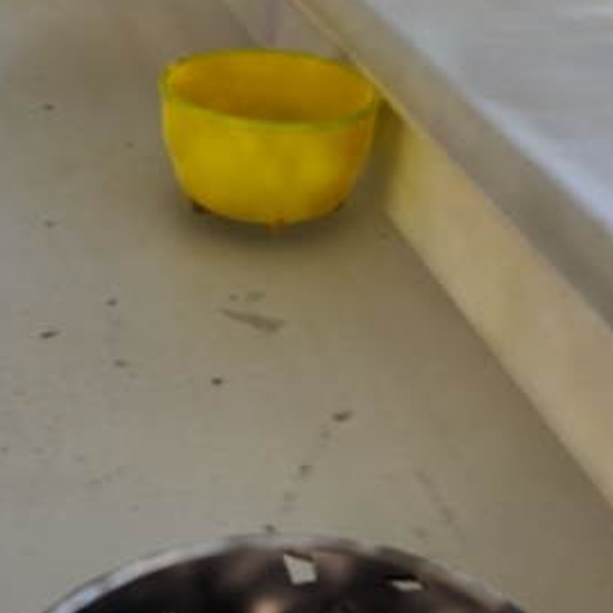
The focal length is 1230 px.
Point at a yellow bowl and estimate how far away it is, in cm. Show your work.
Position in the image: (289, 157)
Endpoints: (163, 111), (362, 161)
Apparent size = sqrt((362 - 163)^2 + (161 - 111)^2) = 205 px
Physical size ≈ 5.3 cm
Depth = focal length * physical size / apparent size = 1230 * 5.3 / 205 = 31.8 cm
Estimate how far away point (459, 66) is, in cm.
23.9
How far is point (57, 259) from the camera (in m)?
0.31
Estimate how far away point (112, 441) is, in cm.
24.3
